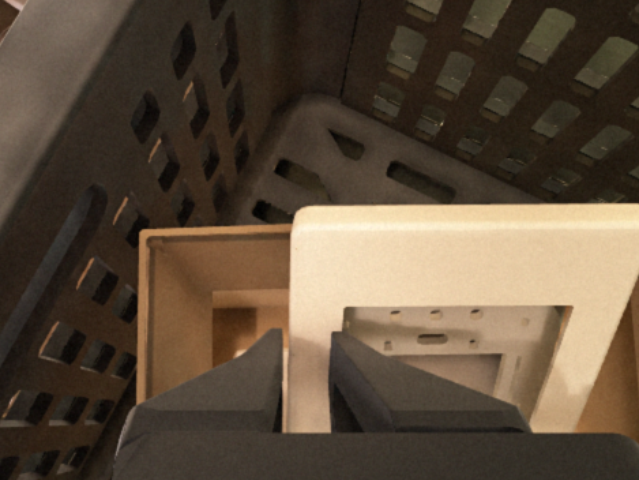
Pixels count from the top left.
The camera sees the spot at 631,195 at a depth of 289 mm.
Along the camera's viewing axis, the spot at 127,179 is 188 mm out.
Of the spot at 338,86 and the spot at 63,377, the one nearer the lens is the spot at 63,377.
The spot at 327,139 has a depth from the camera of 327 mm.
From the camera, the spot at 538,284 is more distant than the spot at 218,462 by 70 mm.
